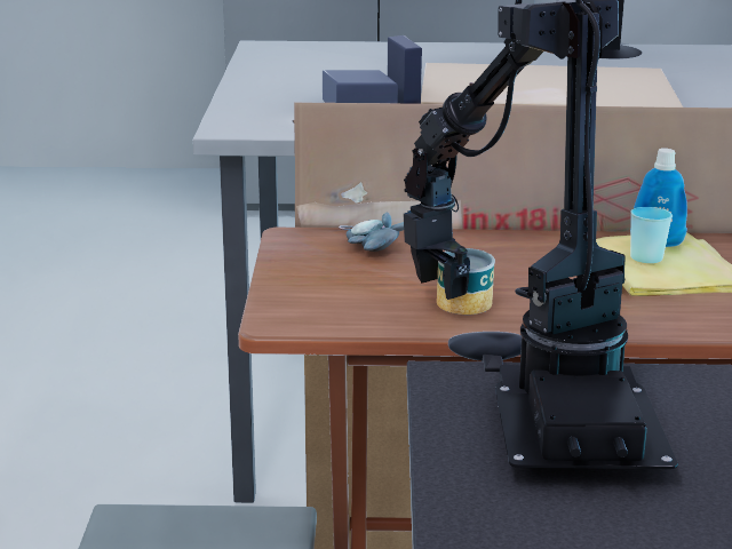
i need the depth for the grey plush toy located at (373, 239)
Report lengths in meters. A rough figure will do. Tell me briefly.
1.6 m.
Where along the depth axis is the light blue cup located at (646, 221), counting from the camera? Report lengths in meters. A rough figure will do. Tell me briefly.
Roughly 1.5 m from the viewpoint.
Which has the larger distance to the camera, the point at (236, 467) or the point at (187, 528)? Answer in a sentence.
I think the point at (236, 467).
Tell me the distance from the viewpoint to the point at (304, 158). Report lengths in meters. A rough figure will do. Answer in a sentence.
I'd estimate 1.7 m.
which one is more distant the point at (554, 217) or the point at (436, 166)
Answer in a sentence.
The point at (554, 217) is the farther one.
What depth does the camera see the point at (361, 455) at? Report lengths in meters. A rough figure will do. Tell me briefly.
About 1.7 m.
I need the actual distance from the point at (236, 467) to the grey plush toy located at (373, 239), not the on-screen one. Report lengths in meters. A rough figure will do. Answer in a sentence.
It's about 0.9 m.
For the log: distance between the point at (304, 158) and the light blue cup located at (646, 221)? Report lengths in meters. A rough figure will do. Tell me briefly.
Best guess: 0.5 m.
